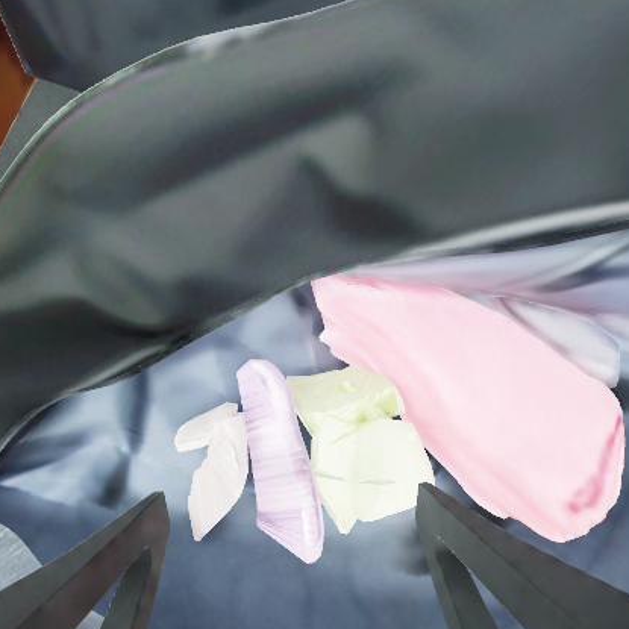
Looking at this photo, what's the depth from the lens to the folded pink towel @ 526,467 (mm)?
About 203 millimeters

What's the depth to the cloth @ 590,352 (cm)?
About 21.8 centimeters

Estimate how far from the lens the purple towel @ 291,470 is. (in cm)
About 21.8 centimeters

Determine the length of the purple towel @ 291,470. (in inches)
About 4.4 inches

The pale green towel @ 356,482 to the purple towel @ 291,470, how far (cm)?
About 4.0 centimeters

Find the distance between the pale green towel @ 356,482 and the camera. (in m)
About 0.219 meters

